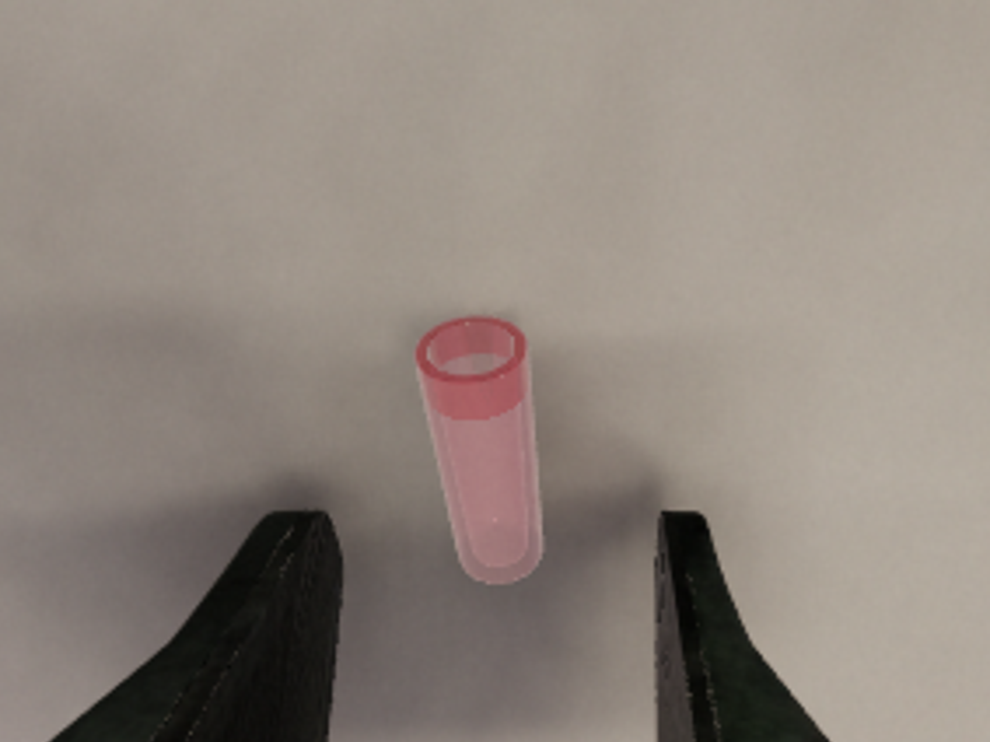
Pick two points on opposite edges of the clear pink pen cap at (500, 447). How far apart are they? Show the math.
Real span ≈ 1.2 cm
Opposite edges: (438, 455), (534, 443)
Apparent span = √((534 - 438)² + (455 - 443)²) = 97 px
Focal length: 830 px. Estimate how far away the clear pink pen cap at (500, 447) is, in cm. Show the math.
Depth = focal length × real span / apparent span = 830 × 1.2 / 97 = 10.3 cm
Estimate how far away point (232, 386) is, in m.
0.11
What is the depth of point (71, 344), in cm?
10.7
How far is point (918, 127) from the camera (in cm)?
9.0
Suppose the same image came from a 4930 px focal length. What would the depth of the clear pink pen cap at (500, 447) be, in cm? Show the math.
Depth = focal length × real span / apparent span = 4930 × 1.2 / 97 = 61.0 cm
